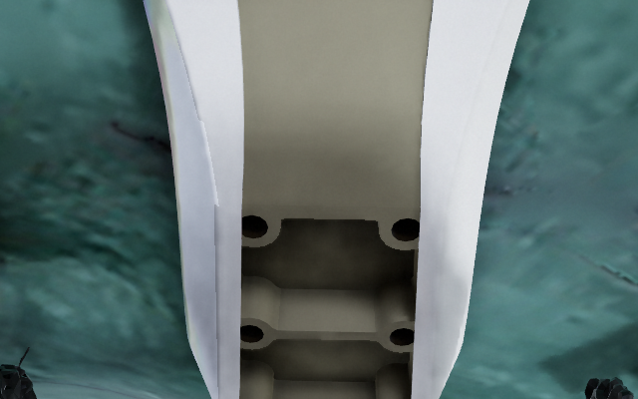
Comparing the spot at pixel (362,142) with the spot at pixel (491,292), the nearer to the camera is the spot at pixel (362,142).
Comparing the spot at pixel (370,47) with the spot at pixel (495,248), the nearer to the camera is the spot at pixel (370,47).
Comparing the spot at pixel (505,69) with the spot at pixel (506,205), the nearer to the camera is the spot at pixel (505,69).
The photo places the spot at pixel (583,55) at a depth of 4 in.
